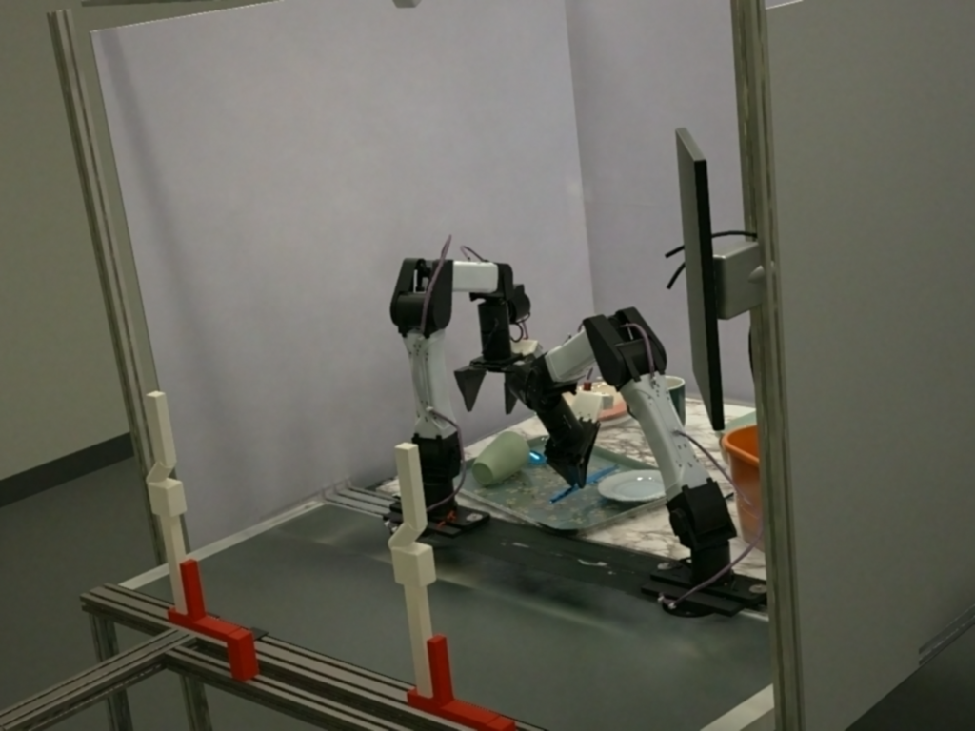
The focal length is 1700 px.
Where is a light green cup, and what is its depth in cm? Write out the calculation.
Location: (505, 455)
Edges: (473, 475), (525, 441)
Span in pixels = sqrt((525 - 473)**2 + (475 - 441)**2) = 62 px
True span ~ 12.2 cm
Distance = focal length * true span / span in pixels = 1700 * 12.2 / 62 = 334.5 cm
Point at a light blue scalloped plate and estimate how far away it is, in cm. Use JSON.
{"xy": [646, 491], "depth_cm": 306.5}
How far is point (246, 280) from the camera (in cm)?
308.3
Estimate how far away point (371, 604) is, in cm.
274.6
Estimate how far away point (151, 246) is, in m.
2.94
